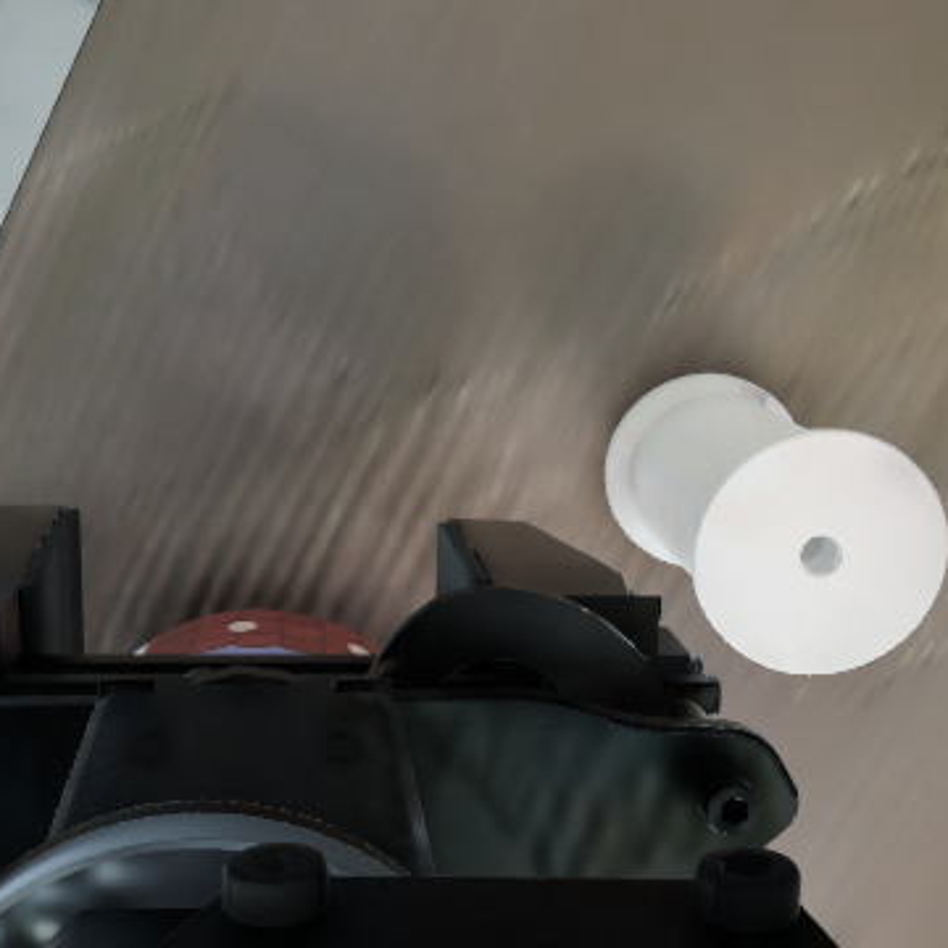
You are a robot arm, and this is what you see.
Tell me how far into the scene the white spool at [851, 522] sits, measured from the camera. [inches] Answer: Looks like 6 inches.
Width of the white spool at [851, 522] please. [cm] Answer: About 3 centimeters across.
